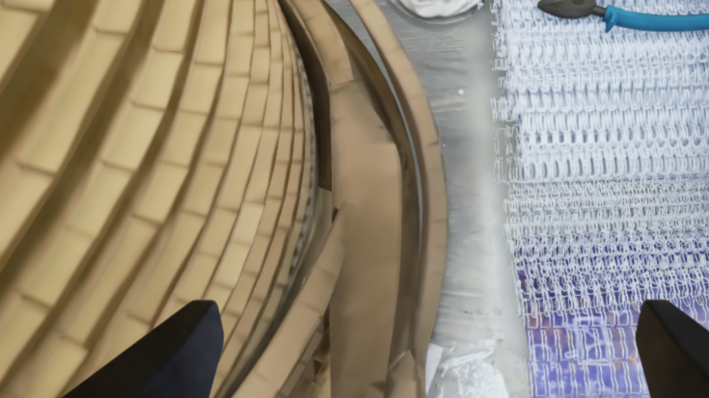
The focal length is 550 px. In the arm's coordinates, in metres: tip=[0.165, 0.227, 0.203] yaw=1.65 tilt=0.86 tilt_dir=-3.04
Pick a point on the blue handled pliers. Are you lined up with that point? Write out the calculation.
Blue handled pliers: at (554, 1)
Going straight down, the gripper lands at: (444, 367)
Error right in the image: about 0.086 m
Error up in the image: about 0.253 m
Image right, in the arm's axes = (cos(yaw), sin(yaw)) = (cos(1.65), sin(1.65)) = (-0.079, 0.997)
Image up, in the arm's axes = (-sin(yaw), cos(yaw)) = (-0.997, -0.079)
Move = error right * image right + error up * image up = 0.086 * (-0.079, 0.997) + 0.253 * (-0.997, -0.079) = (-0.259, 0.066) m
Goal = tip + move = (0.165, 0.227) + (-0.259, 0.066) = (-0.094, 0.293) m
Distance to move = sqrt((-0.259)^2 + 0.066^2) = 0.267 m
Lined up (within 0.02 m)? 0.267 >= 0.02, so no
